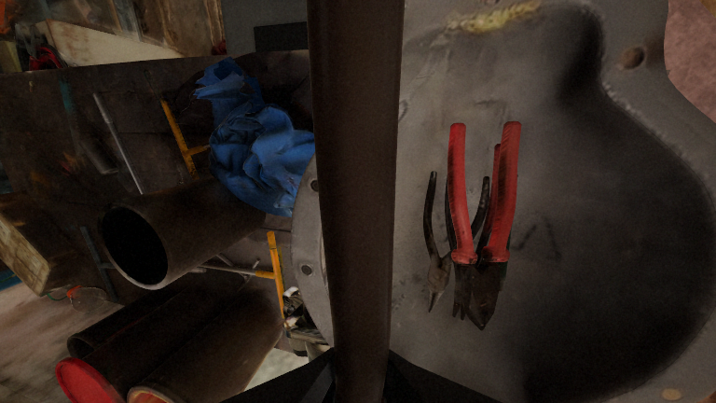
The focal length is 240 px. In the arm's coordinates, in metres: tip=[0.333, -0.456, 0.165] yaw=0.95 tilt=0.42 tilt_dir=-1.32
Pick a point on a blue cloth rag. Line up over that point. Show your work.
Blue cloth rag: at (268, 183)
Where the gripper would land: (397, 235)
Gap right in the image ≈ -0.139 m
Gap up in the image ≈ 0.050 m
Image right, in the arm's axes = (cos(yaw), sin(yaw)) = (cos(0.95), sin(0.95)) = (0.582, 0.813)
Image up, in the arm's axes = (-sin(yaw), cos(yaw)) = (-0.813, 0.582)
Move = gap right · image right + gap up · image up = -0.139 · (0.582, 0.813) + 0.050 · (-0.813, 0.582) = (-0.122, -0.084) m
Target = tip + move = (0.333, -0.456) + (-0.122, -0.084) = (0.211, -0.540) m
Length of the move = √((-0.122)² + (-0.084)²) = 0.148 m
Lined up already (within 0.02 m)? 0.148 ≥ 0.02, so no
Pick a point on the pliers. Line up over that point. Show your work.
Pliers: at (437, 273)
Where the gripper would land: (397, 235)
Gap right in the image ≈ 0.042 m
Gap up in the image ≈ -0.026 m
Image right, in the arm's axes = (cos(yaw), sin(yaw)) = (cos(0.95), sin(0.95)) = (0.582, 0.813)
Image up, in the arm's axes = (-sin(yaw), cos(yaw)) = (-0.813, 0.582)
Move = gap right · image right + gap up · image up = 0.042 · (0.582, 0.813) + (-0.026) · (-0.813, 0.582) = (0.046, 0.019) m
Target = tip + move = (0.333, -0.456) + (0.046, 0.019) = (0.379, -0.437) m
Length of the move = √(0.046² + 0.019²) = 0.050 m
Lined up already (within 0.02 m)? 0.050 ≥ 0.02, so no
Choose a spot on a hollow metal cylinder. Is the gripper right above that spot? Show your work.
Hollow metal cylinder: at (204, 213)
Where the gripper would land: (397, 235)
Gap right in the image ≈ -0.202 m
Gap up in the image ≈ 0.019 m
Image right, in the arm's axes = (cos(yaw), sin(yaw)) = (cos(0.95), sin(0.95)) = (0.582, 0.813)
Image up, in the arm's axes = (-sin(yaw), cos(yaw)) = (-0.813, 0.582)
Move = gap right · image right + gap up · image up = -0.202 · (0.582, 0.813) + 0.019 · (-0.813, 0.582) = (-0.133, -0.153) m
Target = tip + move = (0.333, -0.456) + (-0.133, -0.153) = (0.200, -0.609) m
Length of the move = √((-0.133)² + (-0.153)²) = 0.203 m
Lined up (within 0.02 m)? 0.203 ≥ 0.02, so no
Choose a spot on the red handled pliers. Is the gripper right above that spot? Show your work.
Red handled pliers: at (481, 305)
Where the gripper would land: (397, 235)
Gap right in the image ≈ 0.083 m
Gap up in the image ≈ -0.049 m
Image right, in the arm's axes = (cos(yaw), sin(yaw)) = (cos(0.95), sin(0.95)) = (0.582, 0.813)
Image up, in the arm's axes = (-sin(yaw), cos(yaw)) = (-0.813, 0.582)
Move = gap right · image right + gap up · image up = 0.083 · (0.582, 0.813) + (-0.049) · (-0.813, 0.582) = (0.088, 0.039) m
Target = tip + move = (0.333, -0.456) + (0.088, 0.039) = (0.421, -0.417) m
Length of the move = √(0.088² + 0.039²) = 0.096 m
Lined up (within 0.02 m)? 0.096 ≥ 0.02, so no
